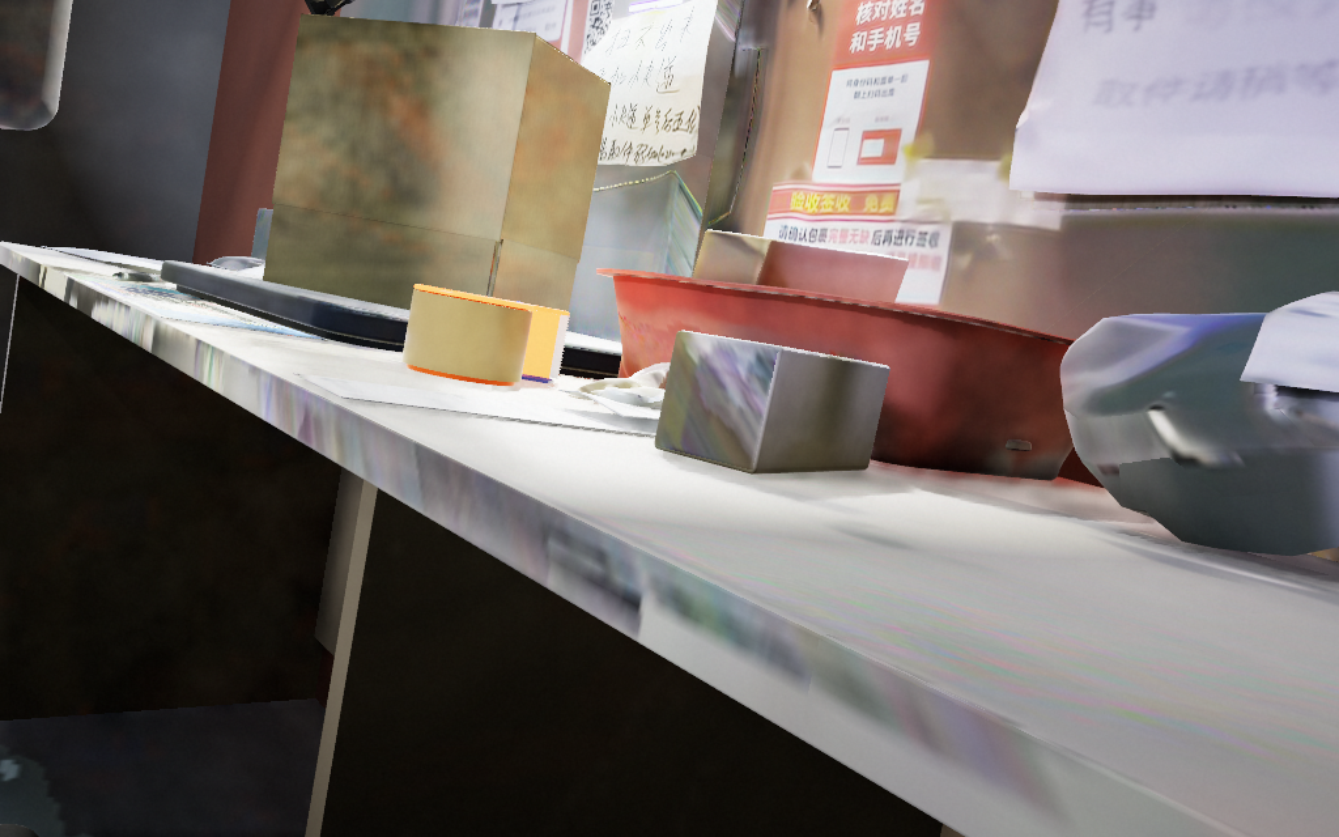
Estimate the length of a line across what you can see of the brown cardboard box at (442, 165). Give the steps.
Actual span ~ 29.7 cm
Opposite edges: (281, 141), (592, 189)
Span in the image = sqrt((592 - 281)**2 + (189 - 141)**2) = 315 px
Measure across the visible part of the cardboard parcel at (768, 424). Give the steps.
Actual span ~ 6.0 cm
Opposite edges: (759, 473), (783, 346)
Span in the image = sqrt((783 - 759)**2 + (473 - 346)**2) = 129 px
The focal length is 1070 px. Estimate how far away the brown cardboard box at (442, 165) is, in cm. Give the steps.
Depth = focal length * actual span / span in the image = 1070 * 29.7 / 315 = 100.9 cm
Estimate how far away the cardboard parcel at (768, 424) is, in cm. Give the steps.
Depth = focal length * actual span / span in the image = 1070 * 6.0 / 129 = 49.8 cm
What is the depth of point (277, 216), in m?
1.023
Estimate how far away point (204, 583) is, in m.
1.834
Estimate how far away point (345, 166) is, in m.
0.992
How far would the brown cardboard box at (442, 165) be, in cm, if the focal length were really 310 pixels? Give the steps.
Depth = focal length * actual span / span in the image = 310 * 29.7 / 315 = 29.2 cm
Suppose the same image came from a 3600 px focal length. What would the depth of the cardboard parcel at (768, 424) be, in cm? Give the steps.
Depth = focal length * actual span / span in the image = 3600 * 6.0 / 129 = 167.4 cm
